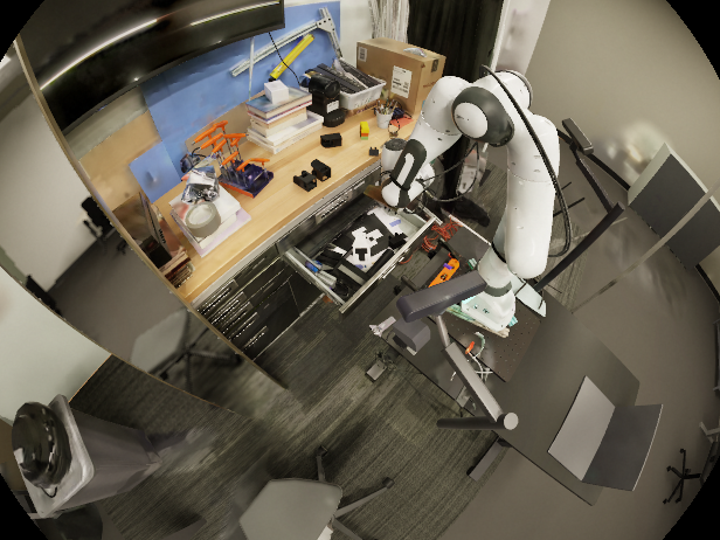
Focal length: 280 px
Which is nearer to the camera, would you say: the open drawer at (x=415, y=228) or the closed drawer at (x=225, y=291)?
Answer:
The closed drawer.
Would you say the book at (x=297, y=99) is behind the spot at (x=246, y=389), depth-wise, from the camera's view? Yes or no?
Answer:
No.
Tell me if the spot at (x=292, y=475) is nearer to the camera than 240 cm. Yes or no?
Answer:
Yes.
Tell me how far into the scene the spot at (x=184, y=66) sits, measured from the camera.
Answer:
82.0 cm.
